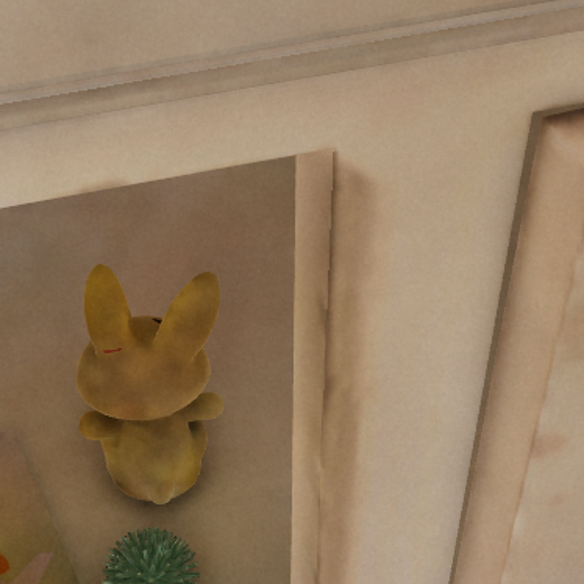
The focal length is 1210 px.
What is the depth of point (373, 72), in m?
0.24
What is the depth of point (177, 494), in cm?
52.5
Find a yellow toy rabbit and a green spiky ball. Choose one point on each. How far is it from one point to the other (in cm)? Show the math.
Yellow toy rabbit: pixel (156, 411), depth ≈ 48.8 cm
Green spiky ball: pixel (152, 578), depth ≈ 46.5 cm
Difference across the image ≈ 6.2 cm
Depth difference = 48.8 - 46.5 = 2.3 cm
Total distance = √(difference across the image² + depth difference²) = √(6.2² + 2.3²) = 6.6 cm
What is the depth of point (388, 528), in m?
0.36
